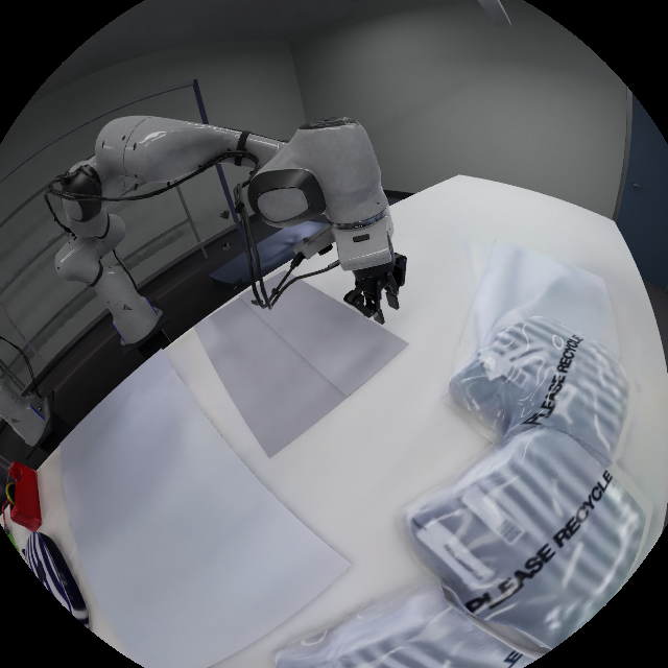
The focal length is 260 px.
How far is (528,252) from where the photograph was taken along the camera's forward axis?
68.5 cm

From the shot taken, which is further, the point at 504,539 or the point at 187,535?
the point at 187,535

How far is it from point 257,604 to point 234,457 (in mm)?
247

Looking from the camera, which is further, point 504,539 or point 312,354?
point 312,354

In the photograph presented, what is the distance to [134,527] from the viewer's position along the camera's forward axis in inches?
11.34

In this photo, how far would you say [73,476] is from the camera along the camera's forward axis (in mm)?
353

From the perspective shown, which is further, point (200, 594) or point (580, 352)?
point (580, 352)

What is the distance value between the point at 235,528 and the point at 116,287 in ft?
2.31

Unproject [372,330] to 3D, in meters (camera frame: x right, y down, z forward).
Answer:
(0.080, -0.008, 0.554)

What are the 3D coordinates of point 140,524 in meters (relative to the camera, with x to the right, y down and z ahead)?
(-0.347, 0.341, 0.294)

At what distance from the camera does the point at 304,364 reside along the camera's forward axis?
0.52m

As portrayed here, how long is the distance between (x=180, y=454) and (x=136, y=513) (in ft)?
0.52

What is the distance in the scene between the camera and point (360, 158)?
25.0 cm

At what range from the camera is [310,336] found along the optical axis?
1.869 feet

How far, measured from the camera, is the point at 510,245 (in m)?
0.73

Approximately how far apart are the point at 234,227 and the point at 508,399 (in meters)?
2.14

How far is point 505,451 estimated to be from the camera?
28.9 centimetres
